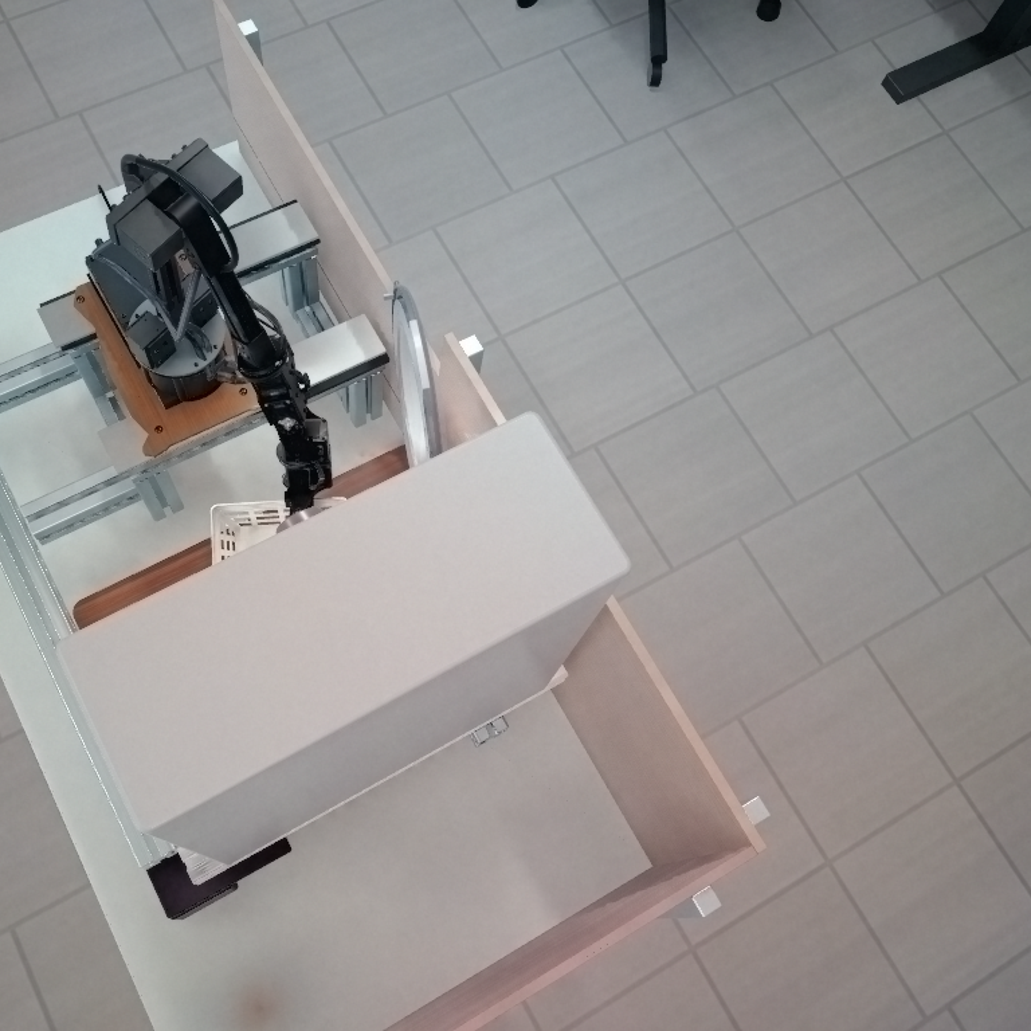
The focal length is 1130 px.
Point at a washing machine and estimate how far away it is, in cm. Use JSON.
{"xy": [348, 689], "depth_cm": 76.2}
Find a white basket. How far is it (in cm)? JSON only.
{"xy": [246, 541], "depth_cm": 127.3}
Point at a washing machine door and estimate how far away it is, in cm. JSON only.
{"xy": [411, 345], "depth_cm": 104.0}
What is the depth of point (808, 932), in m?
2.032
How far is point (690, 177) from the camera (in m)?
2.575
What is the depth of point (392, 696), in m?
0.763
